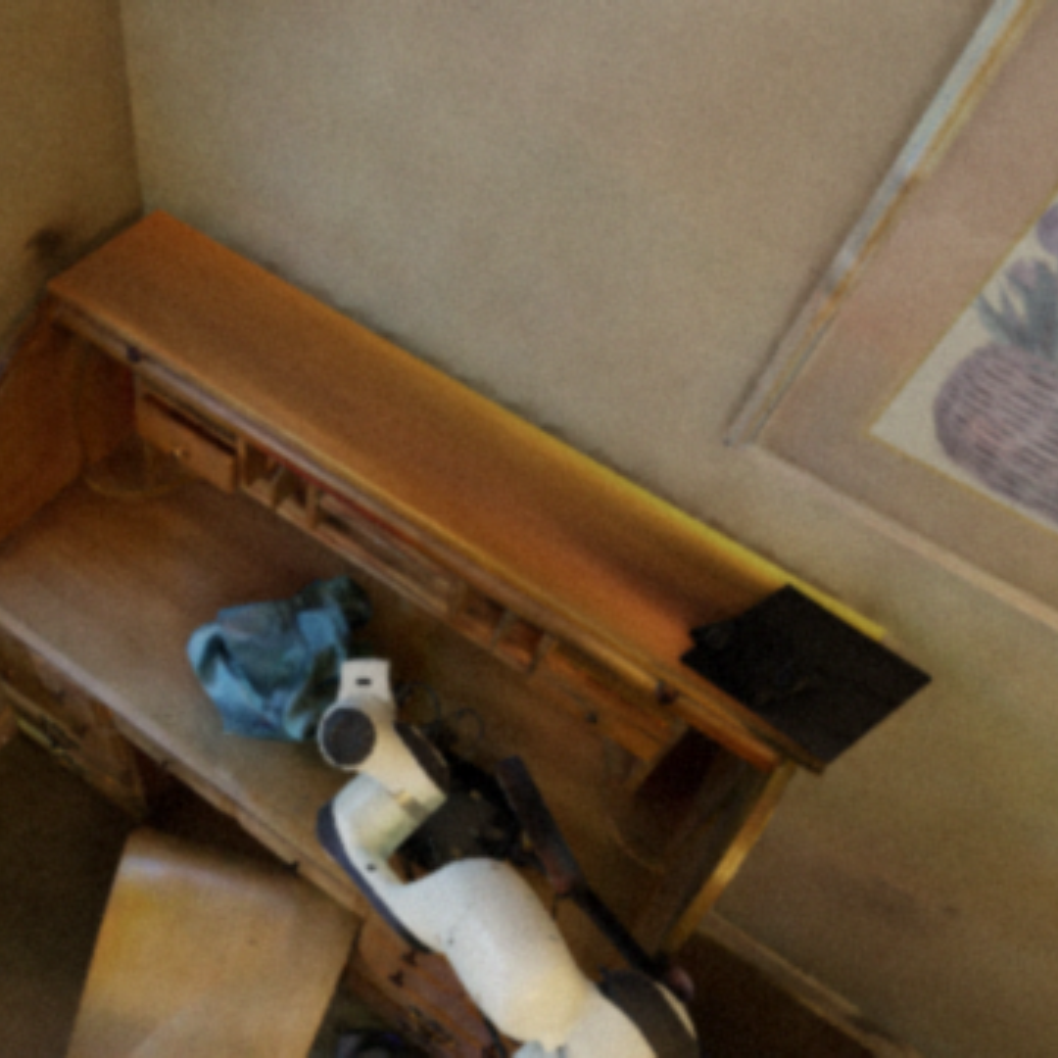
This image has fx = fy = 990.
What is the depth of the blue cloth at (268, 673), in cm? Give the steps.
Actual span ≈ 26.6 cm
Endpoints: (206, 693), (370, 641)
Span in the image = √((370 - 206)² + (693 - 641)²) = 172 px
Depth = focal length · actual span / span in the image = 990 · 26.6 / 172 = 153.1 cm
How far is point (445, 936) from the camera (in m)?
0.99
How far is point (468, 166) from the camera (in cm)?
124.8
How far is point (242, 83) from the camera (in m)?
1.38
